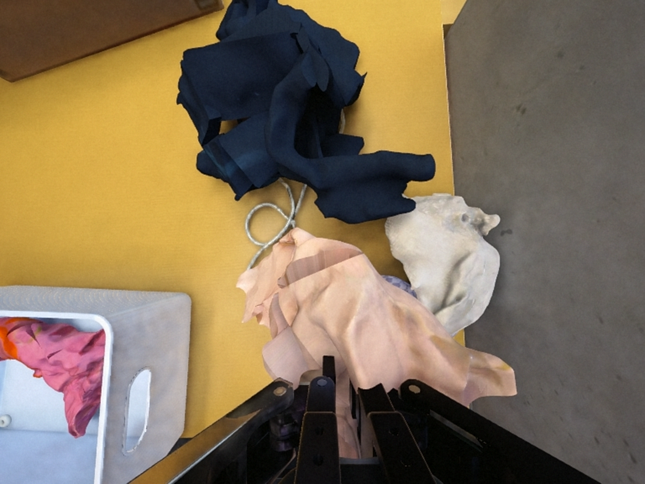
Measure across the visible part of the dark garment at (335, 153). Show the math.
Real size ≈ 30.5 cm
Endpoints: (201, 47), (408, 212)
Size in pixels = √((408 - 201)² + (212 - 47)²) = 265 px
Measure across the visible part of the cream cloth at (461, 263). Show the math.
Real size ≈ 18.1 cm
Endpoints: (423, 196), (486, 307)
Size in pixels = √((486 - 423)² + (307 - 196)²) = 128 px
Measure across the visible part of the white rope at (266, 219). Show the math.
Real size ≈ 7.9 cm
Endpoints: (253, 207), (283, 234)
Size in pixels = √((283 - 253)² + (234 - 207)²) = 40 px
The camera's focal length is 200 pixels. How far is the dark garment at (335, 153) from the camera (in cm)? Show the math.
Depth = focal length · real size / size in pixels = 200 · 30.5 / 265 = 23.0 cm
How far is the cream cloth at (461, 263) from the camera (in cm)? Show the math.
Depth = focal length · real size / size in pixels = 200 · 18.1 / 128 = 28.3 cm
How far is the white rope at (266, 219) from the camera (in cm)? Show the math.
Depth = focal length · real size / size in pixels = 200 · 7.9 / 40 = 39.5 cm
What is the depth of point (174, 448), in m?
1.102
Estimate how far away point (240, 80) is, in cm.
24.0
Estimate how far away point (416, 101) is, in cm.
39.5
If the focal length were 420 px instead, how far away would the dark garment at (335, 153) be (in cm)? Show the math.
Depth = focal length · real size / size in pixels = 420 · 30.5 / 265 = 48.3 cm
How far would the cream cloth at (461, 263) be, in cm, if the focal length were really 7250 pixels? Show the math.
Depth = focal length · real size / size in pixels = 7250 · 18.1 / 128 = 1025.2 cm
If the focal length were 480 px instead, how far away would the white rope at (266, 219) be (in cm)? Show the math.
Depth = focal length · real size / size in pixels = 480 · 7.9 / 40 = 94.8 cm
